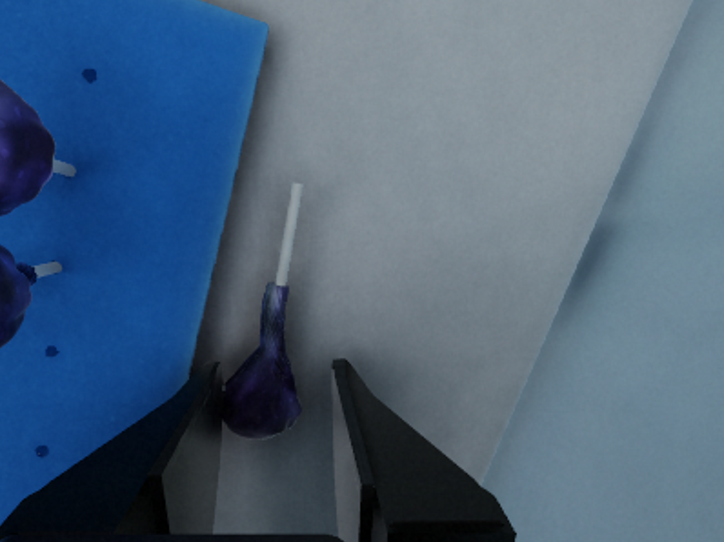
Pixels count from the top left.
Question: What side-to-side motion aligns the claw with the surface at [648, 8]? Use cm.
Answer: Should be 12.1 cm to the right.

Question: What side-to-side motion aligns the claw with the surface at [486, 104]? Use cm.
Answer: Should be 6.8 cm to the right.

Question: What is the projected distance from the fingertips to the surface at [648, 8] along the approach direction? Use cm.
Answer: Close to 3.8 cm.

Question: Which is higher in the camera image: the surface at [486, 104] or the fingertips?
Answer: The surface at [486, 104] is higher in the camera image.

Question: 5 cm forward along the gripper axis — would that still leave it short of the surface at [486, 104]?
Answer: no

